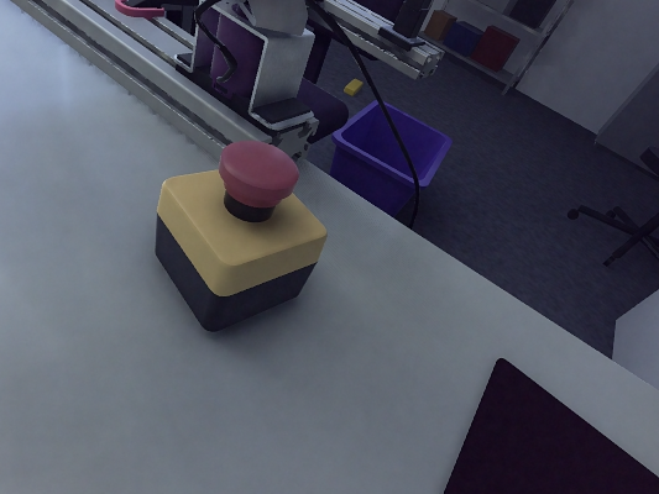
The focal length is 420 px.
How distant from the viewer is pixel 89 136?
30.7 cm

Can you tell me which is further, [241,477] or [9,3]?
[9,3]

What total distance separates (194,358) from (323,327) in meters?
0.081

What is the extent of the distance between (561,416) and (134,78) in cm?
41.9

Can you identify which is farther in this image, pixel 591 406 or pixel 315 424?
pixel 591 406

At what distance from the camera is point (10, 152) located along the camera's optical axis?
0.268m

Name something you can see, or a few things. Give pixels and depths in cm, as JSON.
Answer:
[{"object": "stop button", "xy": [218, 225], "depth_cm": 20.5}]

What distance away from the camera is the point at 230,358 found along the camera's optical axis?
0.221 metres

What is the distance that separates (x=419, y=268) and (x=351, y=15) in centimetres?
51.8

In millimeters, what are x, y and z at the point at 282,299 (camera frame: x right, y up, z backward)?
(-29, -32, -252)

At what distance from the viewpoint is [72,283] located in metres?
0.218

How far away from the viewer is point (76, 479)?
0.525 feet

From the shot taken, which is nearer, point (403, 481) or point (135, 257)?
point (403, 481)

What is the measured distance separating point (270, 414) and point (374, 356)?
0.078 m

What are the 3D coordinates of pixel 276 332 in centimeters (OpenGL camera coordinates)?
(-3.2, -5.1, -24.4)

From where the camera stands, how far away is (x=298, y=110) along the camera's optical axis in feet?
1.101

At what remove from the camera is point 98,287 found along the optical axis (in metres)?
0.222

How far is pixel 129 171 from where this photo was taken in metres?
0.296
